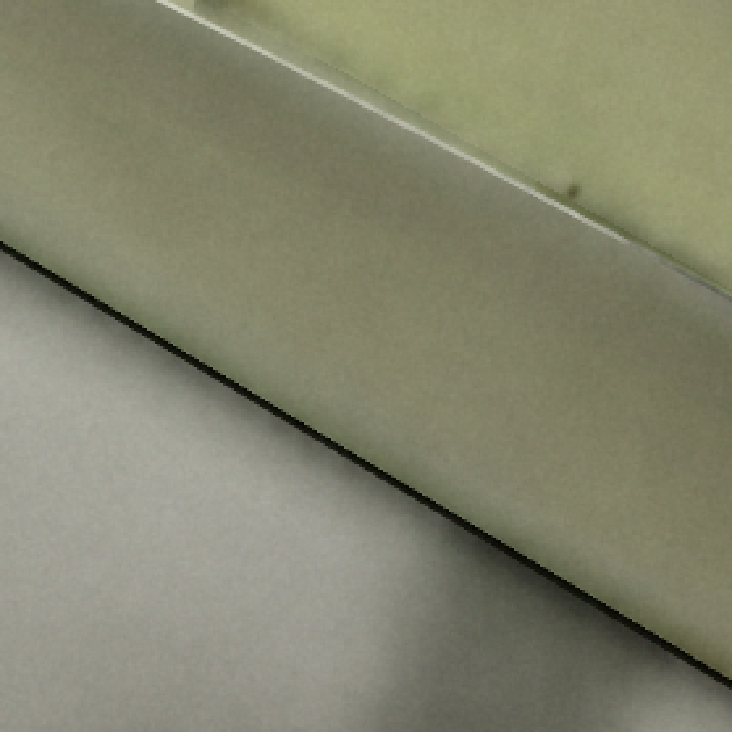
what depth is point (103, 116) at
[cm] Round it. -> 24
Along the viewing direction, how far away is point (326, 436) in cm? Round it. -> 26
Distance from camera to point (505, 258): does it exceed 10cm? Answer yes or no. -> Yes.
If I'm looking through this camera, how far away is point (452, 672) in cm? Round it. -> 24
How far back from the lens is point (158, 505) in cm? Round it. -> 24
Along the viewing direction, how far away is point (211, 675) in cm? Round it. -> 23
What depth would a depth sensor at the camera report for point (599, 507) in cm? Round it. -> 24
